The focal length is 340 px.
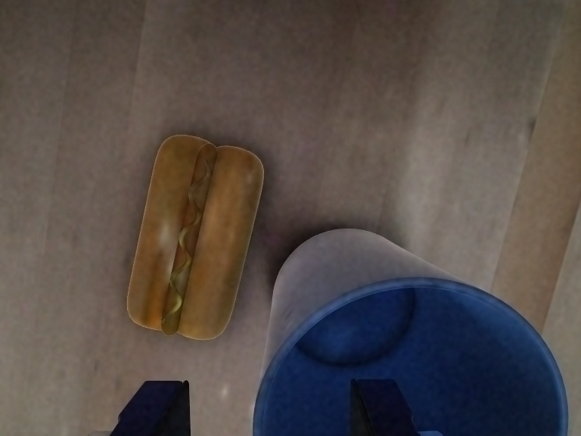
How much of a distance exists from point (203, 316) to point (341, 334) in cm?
7.5

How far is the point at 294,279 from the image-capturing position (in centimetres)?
12.8

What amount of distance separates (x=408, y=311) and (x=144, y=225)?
0.140 meters

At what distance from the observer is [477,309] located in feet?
0.360

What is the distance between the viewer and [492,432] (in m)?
0.109

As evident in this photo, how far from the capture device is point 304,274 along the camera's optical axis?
0.123 m

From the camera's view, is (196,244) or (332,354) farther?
(332,354)

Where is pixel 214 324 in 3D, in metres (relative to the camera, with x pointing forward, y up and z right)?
(0.161, -0.050, -0.035)

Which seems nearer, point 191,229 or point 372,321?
point 191,229

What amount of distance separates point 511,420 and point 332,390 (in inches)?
3.05

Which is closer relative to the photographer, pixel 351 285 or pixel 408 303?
pixel 351 285

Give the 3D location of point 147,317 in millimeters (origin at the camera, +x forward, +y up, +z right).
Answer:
(159, -46, -66)

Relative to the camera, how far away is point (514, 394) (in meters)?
0.104

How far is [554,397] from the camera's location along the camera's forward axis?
0.088 metres

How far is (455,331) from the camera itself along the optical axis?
138mm

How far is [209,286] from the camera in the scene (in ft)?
0.515

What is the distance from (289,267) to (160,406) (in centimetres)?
8.3

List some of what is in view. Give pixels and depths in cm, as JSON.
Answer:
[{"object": "hot dog toy", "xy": [213, 185], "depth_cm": 15.2}]
